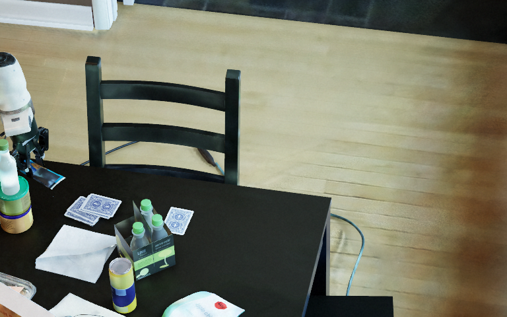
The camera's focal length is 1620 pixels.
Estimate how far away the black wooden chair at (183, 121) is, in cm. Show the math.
Actual size ≈ 40.6 cm
Opposite edges: (87, 113), (240, 127)
Size in the image = sqrt((240 - 87)^2 + (127 - 113)^2) = 154 px
Depth = focal length * actual size / size in the image = 1620 * 40.6 / 154 = 427.1 cm
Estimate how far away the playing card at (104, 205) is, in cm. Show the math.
Actual size ≈ 8.9 cm
Opposite edges: (85, 201), (117, 209)
Size in the image = sqrt((117 - 85)^2 + (209 - 201)^2) = 33 px
Depth = focal length * actual size / size in the image = 1620 * 8.9 / 33 = 436.9 cm
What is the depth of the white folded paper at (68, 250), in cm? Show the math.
Actual size ≈ 15.5 cm
Opposite edges: (48, 245), (106, 260)
Size in the image = sqrt((106 - 48)^2 + (260 - 245)^2) = 60 px
Depth = focal length * actual size / size in the image = 1620 * 15.5 / 60 = 418.5 cm
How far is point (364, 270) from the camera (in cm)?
501.5
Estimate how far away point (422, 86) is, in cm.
563.8
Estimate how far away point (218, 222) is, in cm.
413.9
